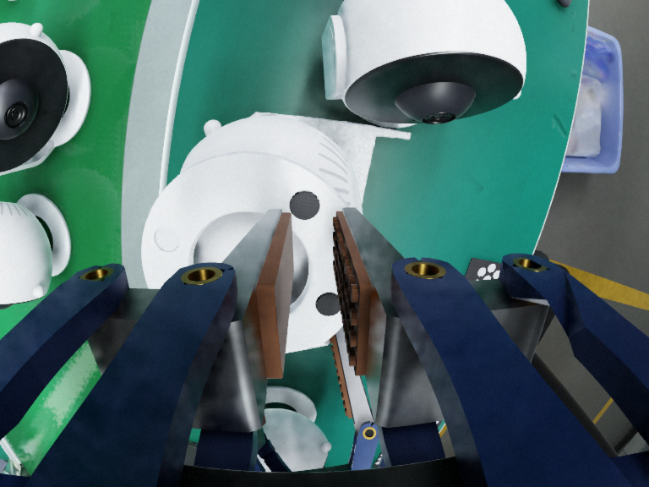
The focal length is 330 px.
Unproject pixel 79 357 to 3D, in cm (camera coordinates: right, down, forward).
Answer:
(-29.2, 13.6, 30.5)

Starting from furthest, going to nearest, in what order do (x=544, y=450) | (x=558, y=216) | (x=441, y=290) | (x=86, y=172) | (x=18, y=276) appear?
(x=558, y=216), (x=86, y=172), (x=18, y=276), (x=441, y=290), (x=544, y=450)

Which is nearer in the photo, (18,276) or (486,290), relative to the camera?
(486,290)

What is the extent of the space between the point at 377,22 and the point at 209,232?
11.4 cm

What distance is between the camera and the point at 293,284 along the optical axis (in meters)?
0.144

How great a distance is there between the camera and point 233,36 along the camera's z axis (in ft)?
0.680

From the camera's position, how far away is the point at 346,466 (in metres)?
0.146

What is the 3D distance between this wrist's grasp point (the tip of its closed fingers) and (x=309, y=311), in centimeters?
3.5

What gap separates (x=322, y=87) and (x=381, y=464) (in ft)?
0.812

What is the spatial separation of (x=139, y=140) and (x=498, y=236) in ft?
1.053

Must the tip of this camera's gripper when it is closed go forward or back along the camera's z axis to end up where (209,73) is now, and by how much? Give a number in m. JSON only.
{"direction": "forward", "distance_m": 0.111}

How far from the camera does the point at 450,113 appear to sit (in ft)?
0.502

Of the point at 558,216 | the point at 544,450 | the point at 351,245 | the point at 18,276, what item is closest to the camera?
the point at 544,450

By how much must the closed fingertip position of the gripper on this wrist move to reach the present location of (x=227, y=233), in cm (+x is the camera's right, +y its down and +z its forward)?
(-3.5, -0.4, 2.6)

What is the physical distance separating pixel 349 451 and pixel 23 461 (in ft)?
2.497

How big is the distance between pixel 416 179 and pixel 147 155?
21.6cm

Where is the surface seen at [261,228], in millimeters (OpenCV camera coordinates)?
(-16, -4, 82)

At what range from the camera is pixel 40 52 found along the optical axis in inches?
5.36

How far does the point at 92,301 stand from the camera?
3.6cm

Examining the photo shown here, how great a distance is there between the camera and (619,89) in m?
0.699

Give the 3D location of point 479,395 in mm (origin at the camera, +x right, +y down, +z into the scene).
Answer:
(12, 12, 22)

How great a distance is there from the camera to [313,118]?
0.660 ft

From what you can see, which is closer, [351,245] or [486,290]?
[486,290]

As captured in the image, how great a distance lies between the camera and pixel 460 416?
21mm

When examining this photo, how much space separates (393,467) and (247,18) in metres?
0.266

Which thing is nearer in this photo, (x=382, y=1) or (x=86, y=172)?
(x=382, y=1)

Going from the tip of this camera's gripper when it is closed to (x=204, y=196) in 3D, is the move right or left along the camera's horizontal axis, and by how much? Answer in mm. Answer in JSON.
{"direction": "left", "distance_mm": 38}
